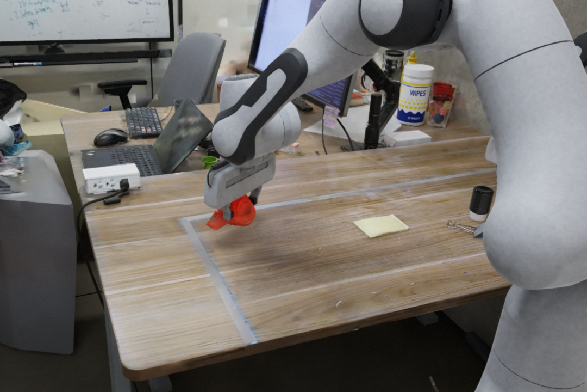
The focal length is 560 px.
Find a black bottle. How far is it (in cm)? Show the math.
Location: (478, 200)
Edge pixels: (478, 214), (484, 186)
Span in the image = √((484 - 478)² + (214 - 186)²) = 29 px
Physical span ≈ 7.1 cm
Distance = focal length · physical span / span in the image = 560 · 7.1 / 29 = 137.1 cm
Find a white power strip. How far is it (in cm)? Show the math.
Location: (97, 175)
Edge pixels: (83, 182), (139, 175)
Span in the image = √((139 - 83)² + (182 - 175)²) = 56 px
Physical span ≈ 14.2 cm
Distance = focal length · physical span / span in the image = 560 · 14.2 / 56 = 142.0 cm
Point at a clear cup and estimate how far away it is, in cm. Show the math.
Location: (441, 107)
Edge pixels: (433, 126), (442, 95)
Span in the image = √((442 - 433)² + (126 - 95)²) = 32 px
Physical span ≈ 12.9 cm
Distance = focal length · physical span / span in the image = 560 · 12.9 / 32 = 225.8 cm
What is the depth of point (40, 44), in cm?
275.0
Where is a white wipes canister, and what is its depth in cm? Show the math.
Location: (410, 100)
Edge pixels: (409, 125), (419, 64)
Span in the image = √((419 - 409)² + (125 - 64)²) = 62 px
Physical span ≈ 23.0 cm
Distance = focal length · physical span / span in the image = 560 · 23.0 / 62 = 207.7 cm
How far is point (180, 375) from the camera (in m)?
2.09
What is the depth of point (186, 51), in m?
2.62
